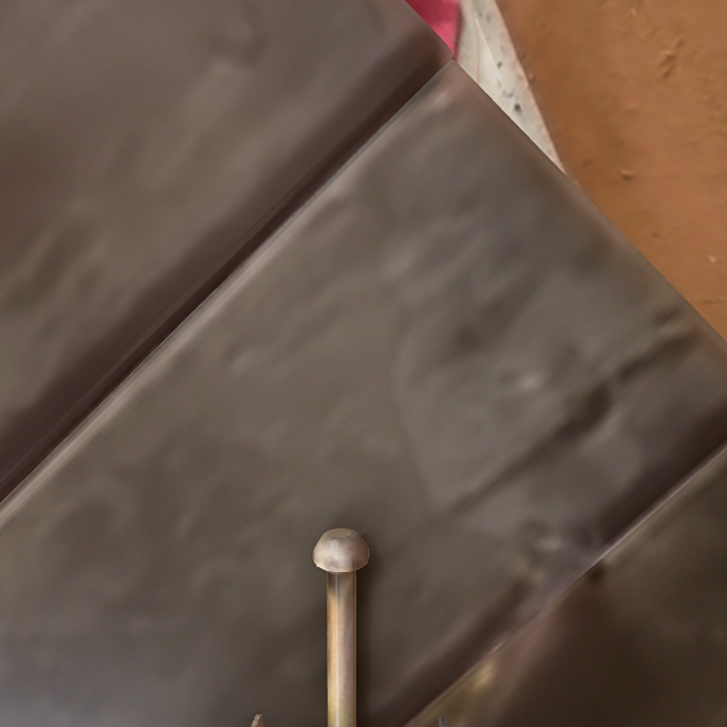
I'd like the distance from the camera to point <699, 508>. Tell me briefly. Estimated at 103 millimetres.
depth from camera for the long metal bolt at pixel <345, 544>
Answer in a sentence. It's 97 millimetres away.
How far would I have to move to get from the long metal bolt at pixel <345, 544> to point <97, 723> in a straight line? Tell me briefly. Just about 59 millimetres.
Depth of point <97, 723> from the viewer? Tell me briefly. Roughly 108 millimetres from the viewpoint.
